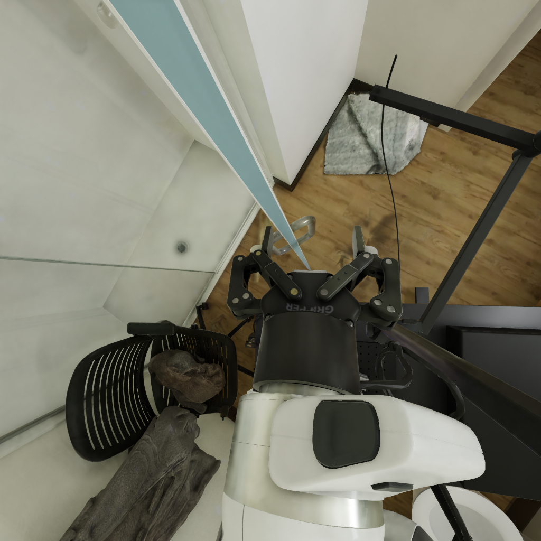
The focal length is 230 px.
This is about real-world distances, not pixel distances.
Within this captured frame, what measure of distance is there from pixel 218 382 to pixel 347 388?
1166 millimetres

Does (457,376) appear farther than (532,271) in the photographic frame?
No

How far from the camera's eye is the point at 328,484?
9.6 centimetres

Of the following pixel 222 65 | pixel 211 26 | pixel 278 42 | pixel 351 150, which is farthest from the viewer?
pixel 351 150

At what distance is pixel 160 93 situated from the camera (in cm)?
132.4

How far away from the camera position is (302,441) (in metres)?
0.106

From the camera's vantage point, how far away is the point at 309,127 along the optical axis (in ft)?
4.252

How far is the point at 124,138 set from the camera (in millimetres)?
1357

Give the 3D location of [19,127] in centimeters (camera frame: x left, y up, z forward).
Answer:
(103.8, 59.0, 96.9)

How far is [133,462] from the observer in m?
0.860

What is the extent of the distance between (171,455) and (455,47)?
2159mm

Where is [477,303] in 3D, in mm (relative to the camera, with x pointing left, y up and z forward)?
(-1252, -200, 1420)

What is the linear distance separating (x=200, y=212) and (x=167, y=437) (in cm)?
139.8

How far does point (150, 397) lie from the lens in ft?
4.512

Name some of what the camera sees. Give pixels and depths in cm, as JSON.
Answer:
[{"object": "crumpled brown cloth", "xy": [197, 378], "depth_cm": 112.8}, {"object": "glass shower door", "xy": [178, 67], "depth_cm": 4.4}, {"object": "black chair", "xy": [79, 375], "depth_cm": 89.7}]

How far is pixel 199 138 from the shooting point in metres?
1.709

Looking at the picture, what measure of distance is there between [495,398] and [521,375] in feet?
2.414

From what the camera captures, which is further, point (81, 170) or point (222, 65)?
point (81, 170)
